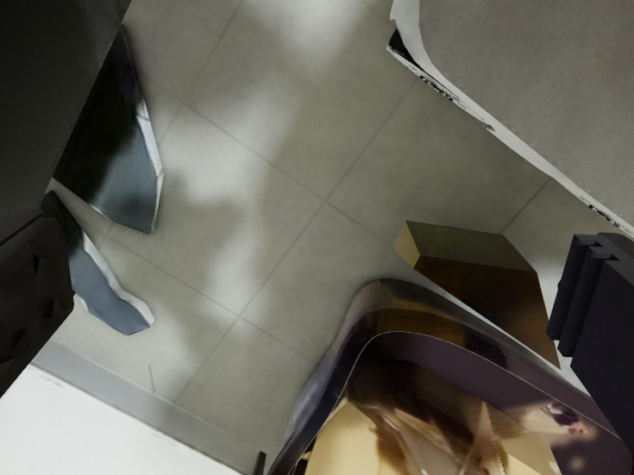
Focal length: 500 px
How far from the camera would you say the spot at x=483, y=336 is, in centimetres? 71.8 centimetres
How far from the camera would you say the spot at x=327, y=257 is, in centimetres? 96.4 centimetres
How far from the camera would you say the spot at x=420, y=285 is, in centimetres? 98.2 centimetres
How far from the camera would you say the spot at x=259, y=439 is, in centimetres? 113.0 centimetres
